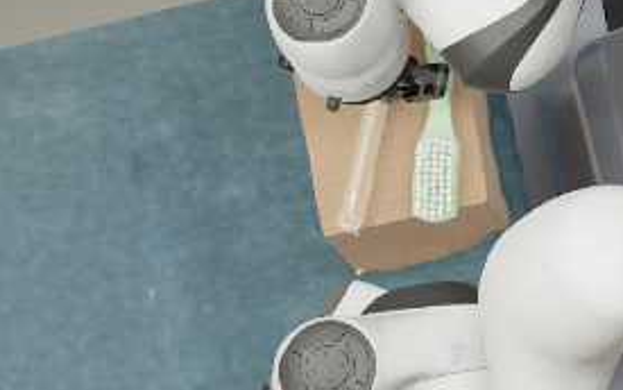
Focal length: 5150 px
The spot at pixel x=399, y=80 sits 3.76 m from the camera.
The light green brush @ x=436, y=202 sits 3.89 m from the camera.
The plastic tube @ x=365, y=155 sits 3.88 m from the camera.
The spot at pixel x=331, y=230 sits 3.90 m from the camera.
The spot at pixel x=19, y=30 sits 2.01 m from the camera.
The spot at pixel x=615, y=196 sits 3.36 m from the camera.
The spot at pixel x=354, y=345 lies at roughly 3.62 m from the camera.
